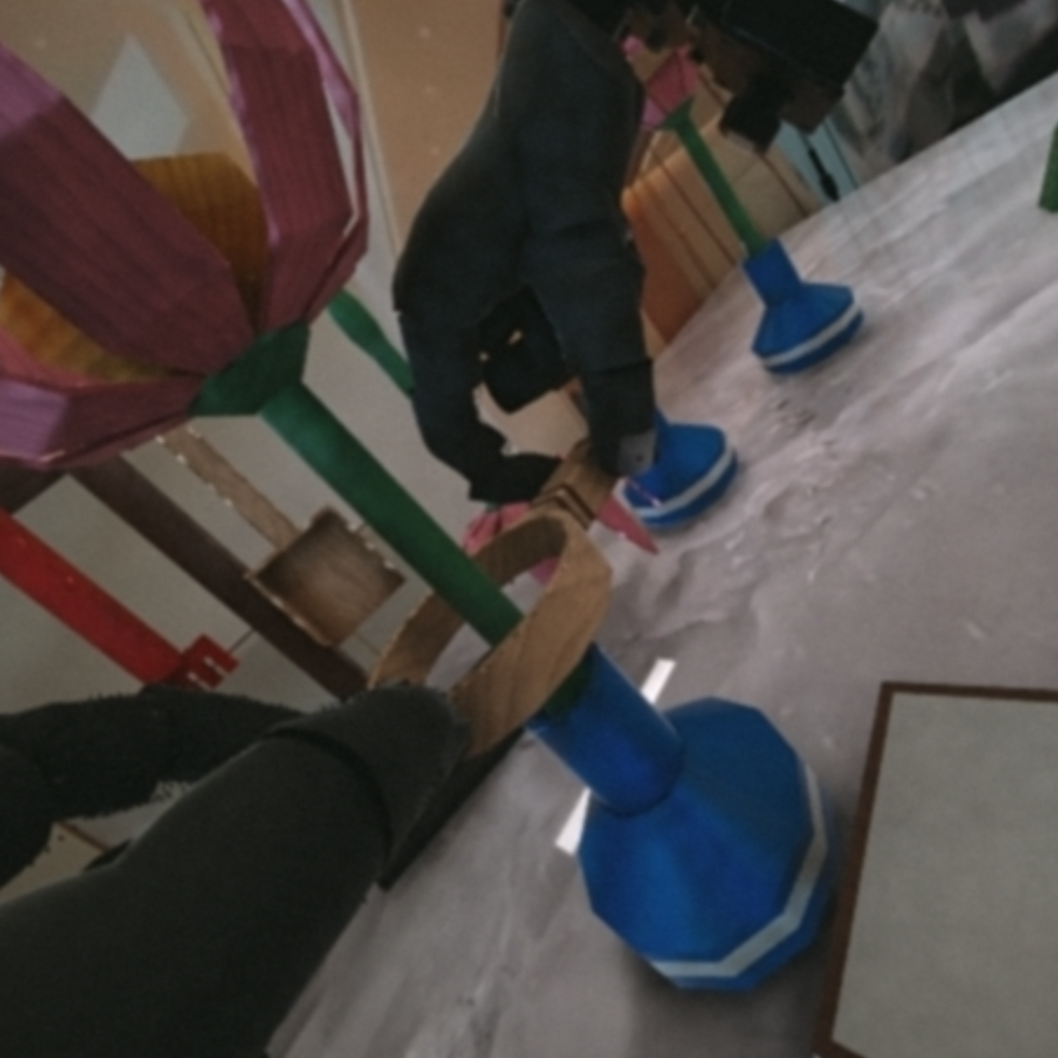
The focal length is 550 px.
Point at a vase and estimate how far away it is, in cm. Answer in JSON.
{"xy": [661, 839], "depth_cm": 16.2}
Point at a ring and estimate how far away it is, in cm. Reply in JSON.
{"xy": [495, 701], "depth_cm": 11.7}
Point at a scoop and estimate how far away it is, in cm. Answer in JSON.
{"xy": [326, 565], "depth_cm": 31.5}
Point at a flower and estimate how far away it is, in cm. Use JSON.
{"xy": [40, 186], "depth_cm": 7.3}
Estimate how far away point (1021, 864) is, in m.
0.113
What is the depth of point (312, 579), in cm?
31.2
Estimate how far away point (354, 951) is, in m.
0.280
